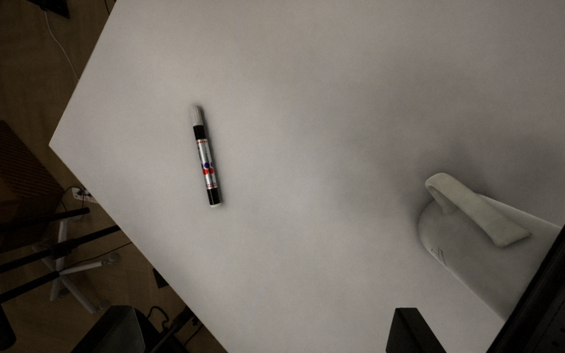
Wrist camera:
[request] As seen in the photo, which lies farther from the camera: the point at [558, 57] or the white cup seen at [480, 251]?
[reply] the point at [558, 57]
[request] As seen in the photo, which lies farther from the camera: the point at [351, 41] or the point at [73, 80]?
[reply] the point at [73, 80]
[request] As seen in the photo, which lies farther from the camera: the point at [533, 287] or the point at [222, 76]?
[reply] the point at [222, 76]
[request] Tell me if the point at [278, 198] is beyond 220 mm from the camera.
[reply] yes
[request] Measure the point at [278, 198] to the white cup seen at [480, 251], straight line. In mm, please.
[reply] 201 mm
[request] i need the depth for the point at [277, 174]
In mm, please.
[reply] 278 mm
